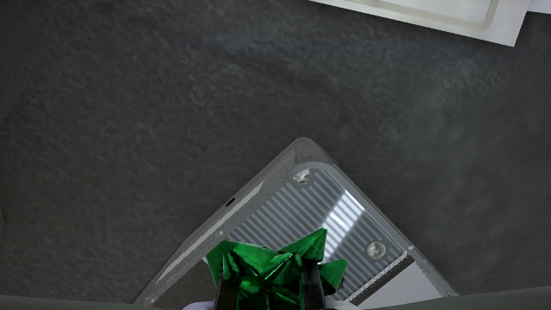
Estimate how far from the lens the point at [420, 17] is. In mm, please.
Roughly 199 millimeters.
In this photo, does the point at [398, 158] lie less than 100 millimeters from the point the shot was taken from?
no
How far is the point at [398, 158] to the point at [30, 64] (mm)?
~166 millimeters
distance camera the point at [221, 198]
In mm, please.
That's 228 millimeters.
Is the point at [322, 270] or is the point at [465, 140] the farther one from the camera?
That would be the point at [465, 140].
